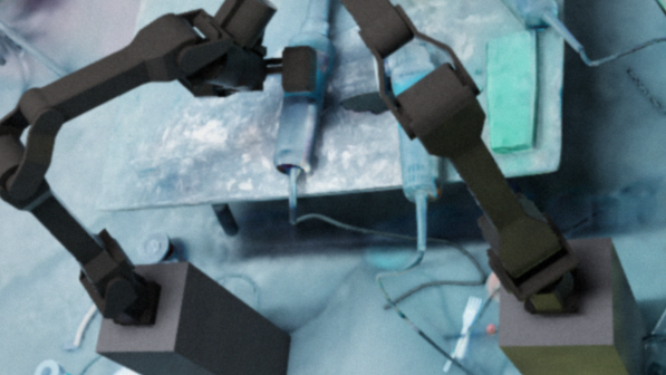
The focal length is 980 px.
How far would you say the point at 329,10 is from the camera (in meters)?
1.554

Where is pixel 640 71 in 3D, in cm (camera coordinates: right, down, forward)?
(53.6, -20.1, 173.1)

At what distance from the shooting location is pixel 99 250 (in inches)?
52.26

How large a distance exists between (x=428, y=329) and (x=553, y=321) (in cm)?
48.1

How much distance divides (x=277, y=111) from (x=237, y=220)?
466 millimetres

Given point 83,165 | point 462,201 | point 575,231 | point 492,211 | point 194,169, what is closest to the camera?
point 492,211

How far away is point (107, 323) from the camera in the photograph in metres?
1.502

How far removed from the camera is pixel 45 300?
81.65 inches

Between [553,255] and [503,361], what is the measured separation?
48.3 centimetres

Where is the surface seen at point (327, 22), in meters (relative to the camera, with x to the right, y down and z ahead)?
(-0.009, -0.257, 1.535)

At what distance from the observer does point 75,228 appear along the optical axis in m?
1.274

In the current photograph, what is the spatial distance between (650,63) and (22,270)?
4.452ft

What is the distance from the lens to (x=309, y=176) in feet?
4.837

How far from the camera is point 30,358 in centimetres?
202.2

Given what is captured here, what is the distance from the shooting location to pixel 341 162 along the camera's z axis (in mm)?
1465

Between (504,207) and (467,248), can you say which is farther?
(467,248)

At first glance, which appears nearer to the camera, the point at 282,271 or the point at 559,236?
the point at 559,236
